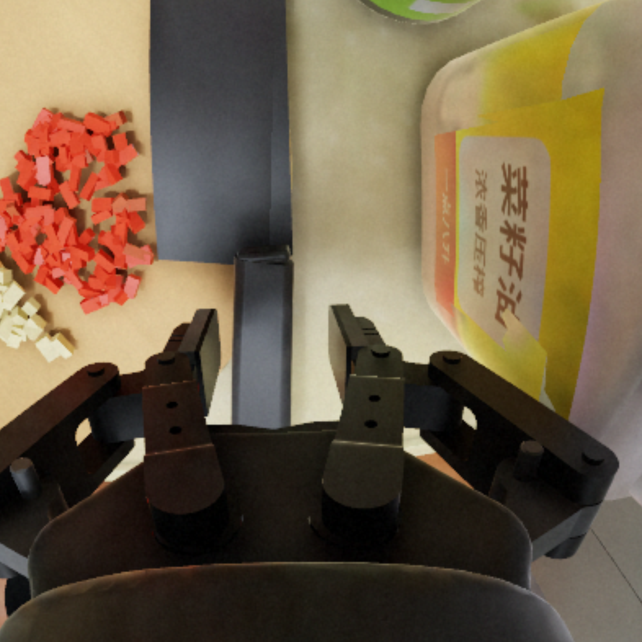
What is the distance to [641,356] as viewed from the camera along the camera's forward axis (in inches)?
2.91

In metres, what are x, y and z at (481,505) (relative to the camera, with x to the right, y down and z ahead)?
(0.027, 0.031, 0.068)

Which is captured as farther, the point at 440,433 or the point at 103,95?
the point at 103,95

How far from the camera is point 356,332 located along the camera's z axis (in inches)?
5.29

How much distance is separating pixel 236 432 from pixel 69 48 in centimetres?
17.3

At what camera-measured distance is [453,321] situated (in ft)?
0.582

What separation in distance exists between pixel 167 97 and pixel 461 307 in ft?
0.465

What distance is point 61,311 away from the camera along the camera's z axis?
188 mm

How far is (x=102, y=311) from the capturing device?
7.52 inches

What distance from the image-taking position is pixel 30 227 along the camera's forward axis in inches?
6.37

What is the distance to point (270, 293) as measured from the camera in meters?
0.180

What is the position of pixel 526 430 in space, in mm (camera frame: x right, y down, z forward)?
(43, 23, 85)

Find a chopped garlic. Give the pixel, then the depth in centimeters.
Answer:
(20, 330), 17.9 centimeters

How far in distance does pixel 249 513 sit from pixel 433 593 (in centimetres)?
4.4

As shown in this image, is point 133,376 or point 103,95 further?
point 103,95

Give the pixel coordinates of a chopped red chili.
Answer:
(79,156)

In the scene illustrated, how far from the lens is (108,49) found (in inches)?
5.82

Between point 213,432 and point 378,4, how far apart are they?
0.174 meters
